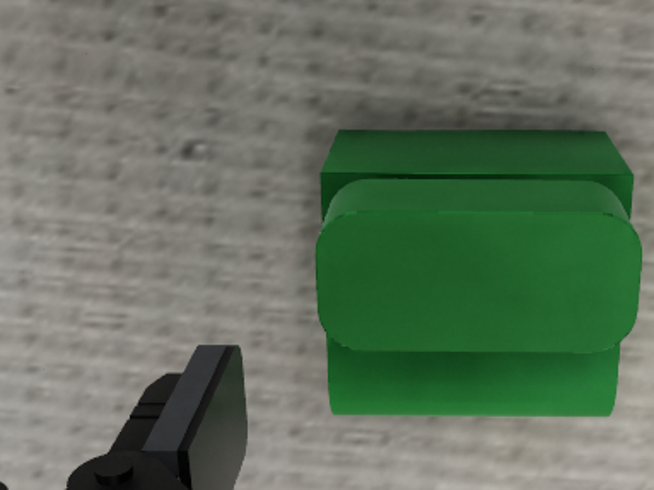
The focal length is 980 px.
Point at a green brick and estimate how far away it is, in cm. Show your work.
Position in the image: (526, 282)
Endpoints: (315, 274), (639, 274)
Span in the image = 639 - 315 = 324 px
Physical span ≈ 6.0 cm
Distance from the camera = focal length * physical span / span in the image = 980 * 6.0 / 324 = 18.1 cm
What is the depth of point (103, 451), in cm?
26.1
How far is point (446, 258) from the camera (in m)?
0.180
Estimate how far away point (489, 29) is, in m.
0.221
